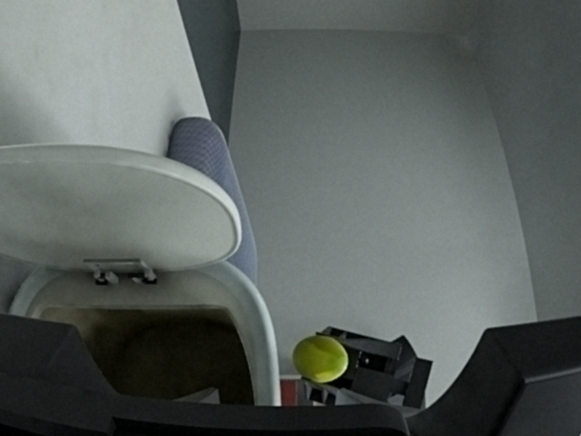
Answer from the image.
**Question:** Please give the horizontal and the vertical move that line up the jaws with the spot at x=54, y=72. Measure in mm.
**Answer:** 129 mm left and 112 mm up in the gripper's frame.

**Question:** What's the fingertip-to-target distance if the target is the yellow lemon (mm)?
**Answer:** The gap is 303 mm.

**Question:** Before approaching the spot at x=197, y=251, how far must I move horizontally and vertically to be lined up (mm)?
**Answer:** 30 mm left and 48 mm up in the gripper's frame.

